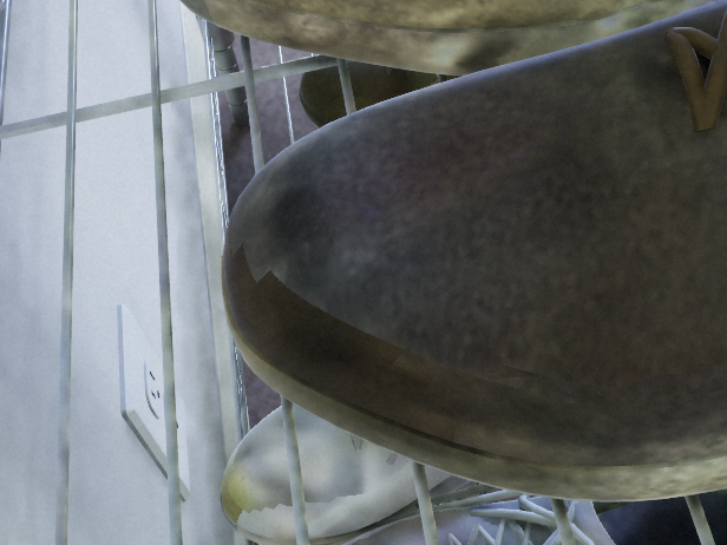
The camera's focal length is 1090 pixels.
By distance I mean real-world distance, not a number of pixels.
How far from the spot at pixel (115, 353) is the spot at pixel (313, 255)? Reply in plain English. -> The Euclidean distance from the spot at pixel (313, 255) to the spot at pixel (115, 353) measures 399 mm.
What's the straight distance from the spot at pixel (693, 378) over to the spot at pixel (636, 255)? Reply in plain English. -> The spot at pixel (693, 378) and the spot at pixel (636, 255) sit about 27 mm from each other.
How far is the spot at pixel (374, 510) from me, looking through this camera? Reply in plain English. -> The camera is separated from the spot at pixel (374, 510) by 688 mm.
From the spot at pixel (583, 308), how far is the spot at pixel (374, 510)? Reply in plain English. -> The real-world distance between the spot at pixel (583, 308) and the spot at pixel (374, 510) is approximately 494 mm.
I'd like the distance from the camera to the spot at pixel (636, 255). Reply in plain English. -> Looking through the camera, the spot at pixel (636, 255) is about 215 mm away.
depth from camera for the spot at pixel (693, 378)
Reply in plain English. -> The distance from the camera to the spot at pixel (693, 378) comes out to 214 mm.
